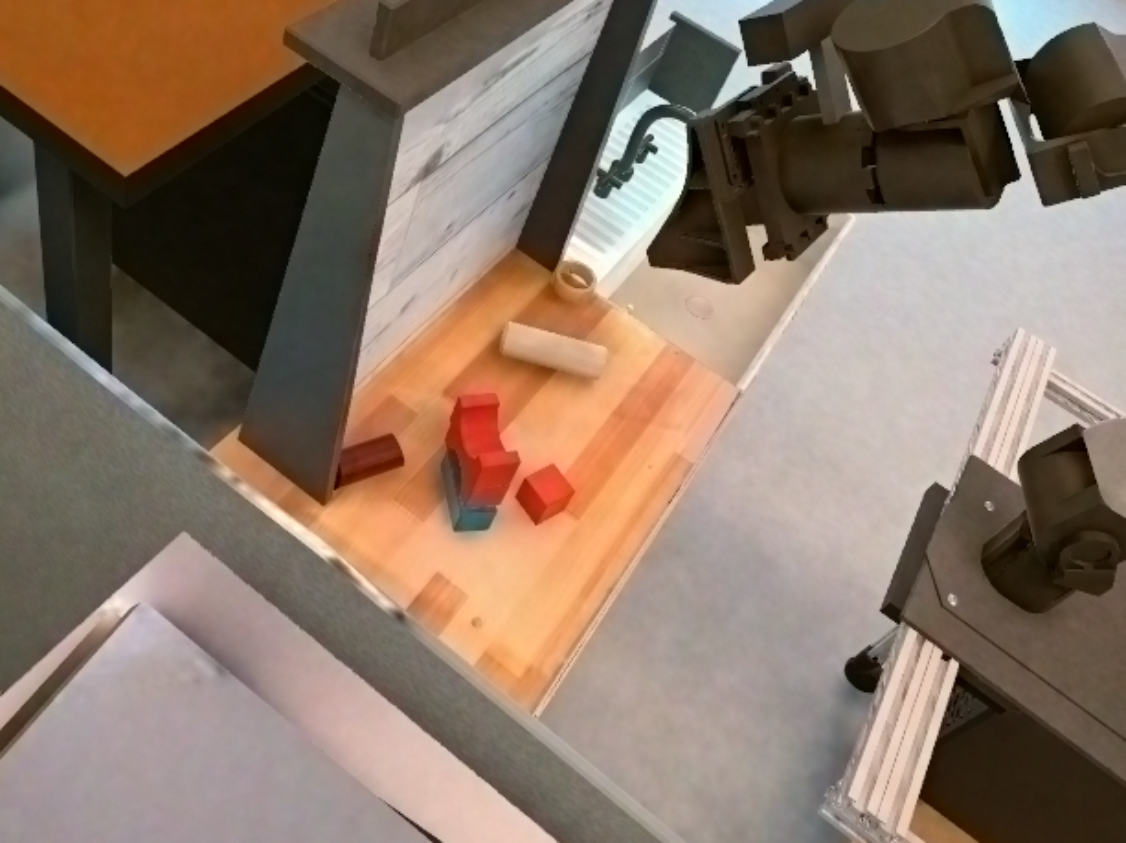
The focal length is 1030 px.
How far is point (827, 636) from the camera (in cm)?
141.5
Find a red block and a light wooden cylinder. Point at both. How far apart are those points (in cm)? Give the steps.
Red block: pixel (467, 421), depth ≈ 73.8 cm
Light wooden cylinder: pixel (542, 351), depth ≈ 86.9 cm
Offset across the image ≈ 7.3 cm
Depth offset = 86.9 - 73.8 = 13.1 cm
Total distance = √(offset across the image² + depth offset²) = √(7.3² + 13.1²) = 15.0 cm
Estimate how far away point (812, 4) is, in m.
0.538
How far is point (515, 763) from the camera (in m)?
0.506
